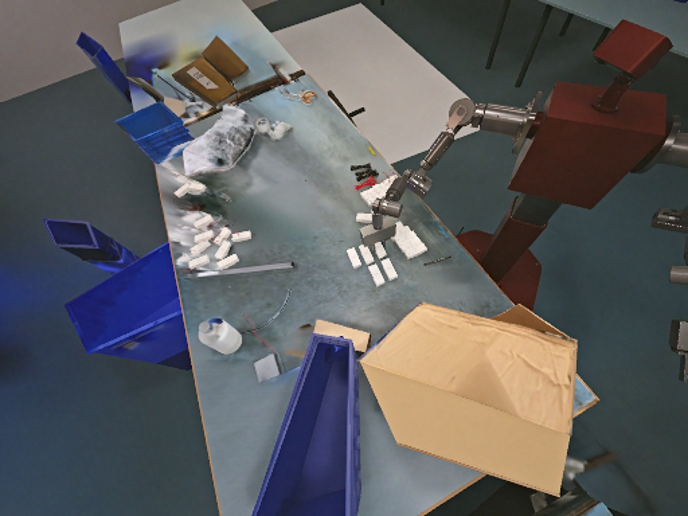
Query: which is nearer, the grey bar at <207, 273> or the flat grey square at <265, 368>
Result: Pretty sure it's the flat grey square.
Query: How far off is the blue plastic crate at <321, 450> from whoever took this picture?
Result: Looks like 94.6 centimeters.
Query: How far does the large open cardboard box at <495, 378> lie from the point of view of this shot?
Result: I'd say 72.0 centimeters.
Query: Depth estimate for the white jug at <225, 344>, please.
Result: 107.5 centimeters from the camera.
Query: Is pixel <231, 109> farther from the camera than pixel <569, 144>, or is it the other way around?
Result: Farther: pixel <231, 109>
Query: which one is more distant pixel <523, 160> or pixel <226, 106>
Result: Pixel <226, 106> is deeper.
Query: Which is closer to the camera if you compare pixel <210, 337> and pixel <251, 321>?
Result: Pixel <210, 337> is in front.
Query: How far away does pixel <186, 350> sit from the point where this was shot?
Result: That's 165.0 centimeters.
